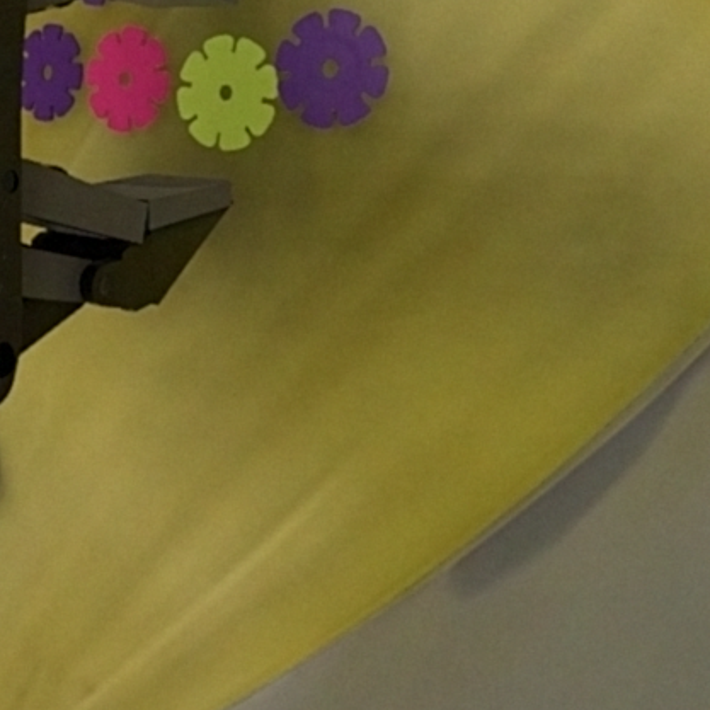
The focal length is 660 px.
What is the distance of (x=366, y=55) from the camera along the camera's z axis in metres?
0.157

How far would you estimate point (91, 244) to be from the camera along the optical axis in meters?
0.130

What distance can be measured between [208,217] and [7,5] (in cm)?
8.8

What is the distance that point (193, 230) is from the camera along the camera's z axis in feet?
0.478

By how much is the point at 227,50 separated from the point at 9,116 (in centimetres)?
11.2

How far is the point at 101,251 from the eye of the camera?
5.07 inches

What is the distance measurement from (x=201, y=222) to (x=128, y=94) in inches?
2.61

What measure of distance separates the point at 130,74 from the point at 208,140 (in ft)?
0.115

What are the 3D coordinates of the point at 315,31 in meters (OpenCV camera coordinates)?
(-0.013, -0.084, 0.158)

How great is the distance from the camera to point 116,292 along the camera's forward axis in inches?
4.80

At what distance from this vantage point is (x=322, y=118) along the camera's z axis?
16.6 cm

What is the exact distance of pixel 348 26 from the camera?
6.11 inches

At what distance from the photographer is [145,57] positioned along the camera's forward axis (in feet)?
0.577

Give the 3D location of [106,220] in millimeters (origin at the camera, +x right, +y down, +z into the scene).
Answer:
(-46, -22, 114)
